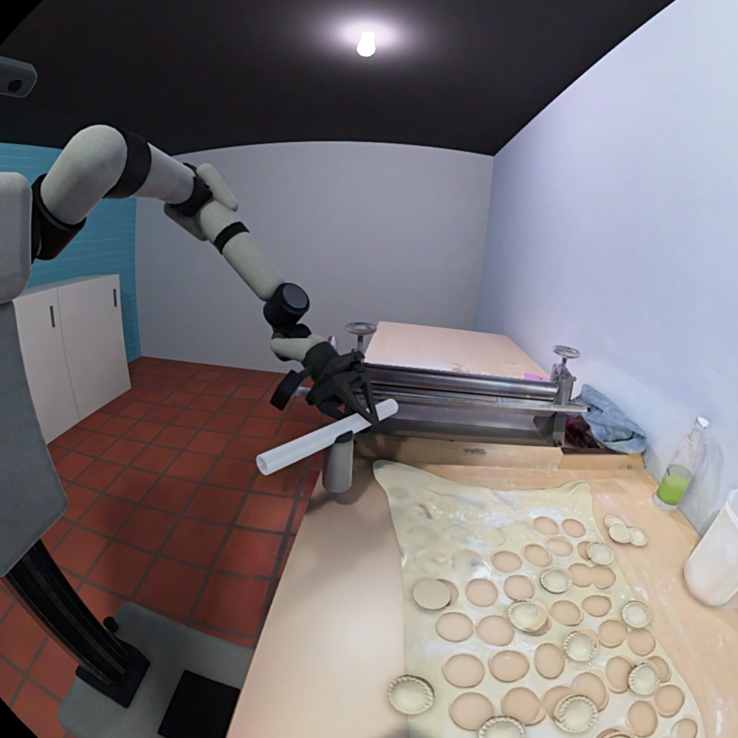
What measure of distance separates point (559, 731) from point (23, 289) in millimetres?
694

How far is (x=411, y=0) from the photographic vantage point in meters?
0.624

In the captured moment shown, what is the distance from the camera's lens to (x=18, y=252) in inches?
8.28

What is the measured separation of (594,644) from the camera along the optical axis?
256mm

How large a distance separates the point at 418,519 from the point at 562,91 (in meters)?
1.644

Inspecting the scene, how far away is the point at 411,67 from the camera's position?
1.074 meters

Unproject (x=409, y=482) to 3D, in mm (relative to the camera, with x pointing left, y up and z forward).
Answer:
(-68, -195, 581)

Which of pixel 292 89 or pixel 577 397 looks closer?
pixel 577 397

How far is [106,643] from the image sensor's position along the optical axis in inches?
16.78

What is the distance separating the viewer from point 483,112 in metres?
1.427

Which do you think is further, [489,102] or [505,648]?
[489,102]

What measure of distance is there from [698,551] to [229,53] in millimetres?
1973

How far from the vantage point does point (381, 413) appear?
20.45 inches

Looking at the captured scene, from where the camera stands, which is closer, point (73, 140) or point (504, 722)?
point (504, 722)

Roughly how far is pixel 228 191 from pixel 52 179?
1.070 ft

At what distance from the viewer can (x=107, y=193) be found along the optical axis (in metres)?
0.289

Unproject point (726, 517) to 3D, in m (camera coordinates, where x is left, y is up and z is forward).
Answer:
(-0.482, -0.204, 0.266)
